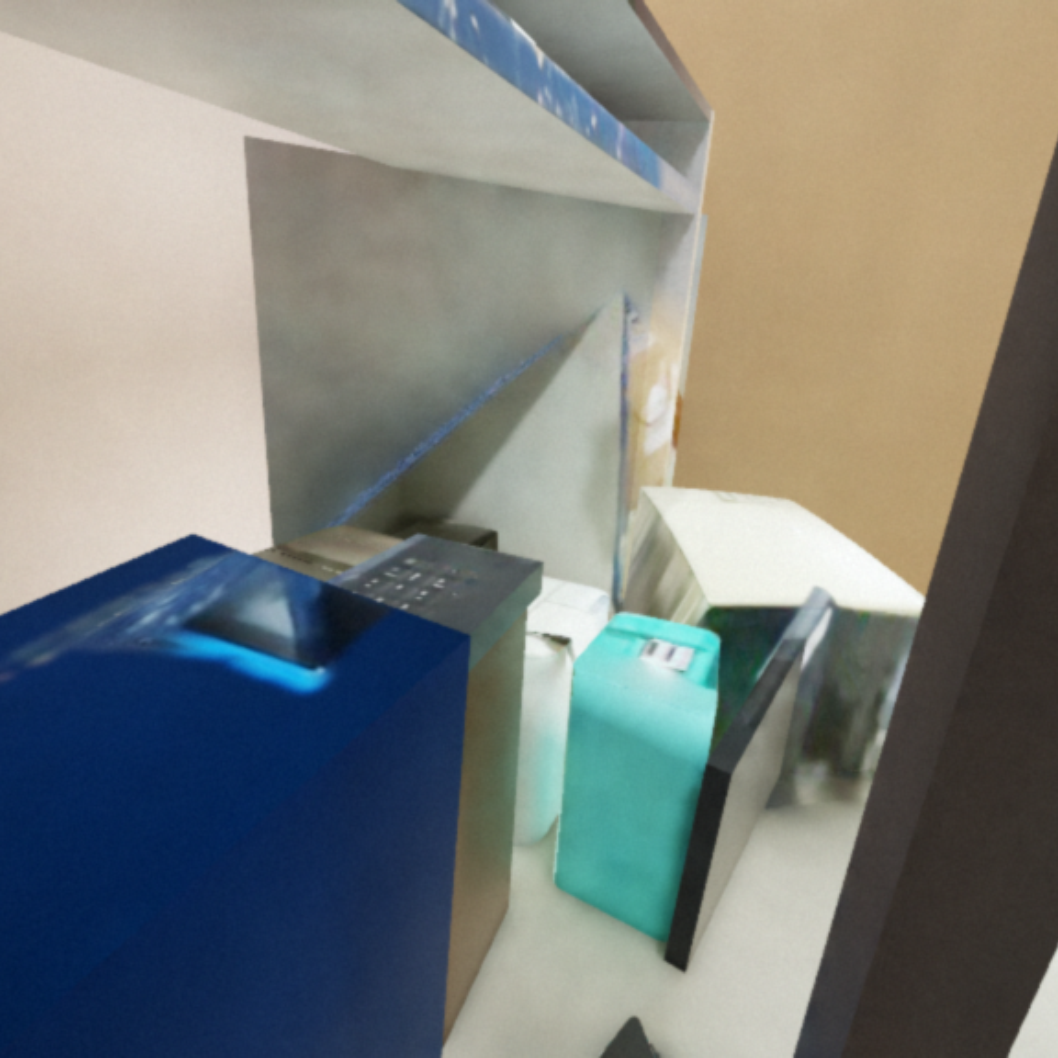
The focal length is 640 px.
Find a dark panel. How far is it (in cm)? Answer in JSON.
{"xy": [742, 763], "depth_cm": 49.3}
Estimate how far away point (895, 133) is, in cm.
109.7
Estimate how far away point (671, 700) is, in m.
0.494
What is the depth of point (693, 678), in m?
0.527
